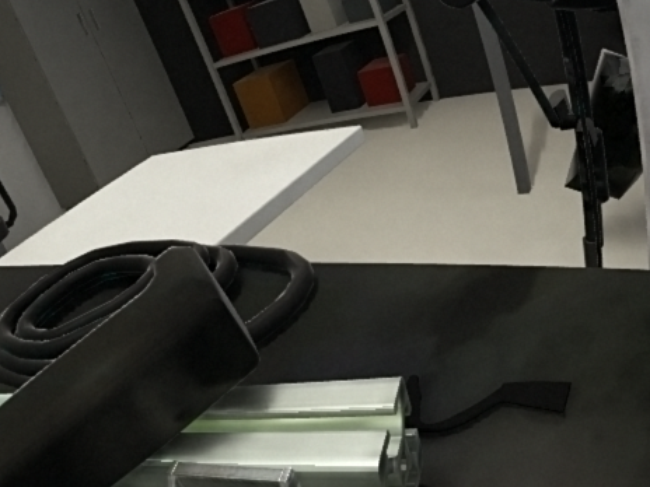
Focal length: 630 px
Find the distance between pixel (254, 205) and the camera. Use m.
About 0.70 m
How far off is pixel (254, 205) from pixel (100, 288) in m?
About 0.26 m
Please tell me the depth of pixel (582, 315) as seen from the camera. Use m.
About 0.27 m
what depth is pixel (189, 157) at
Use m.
About 1.01 m
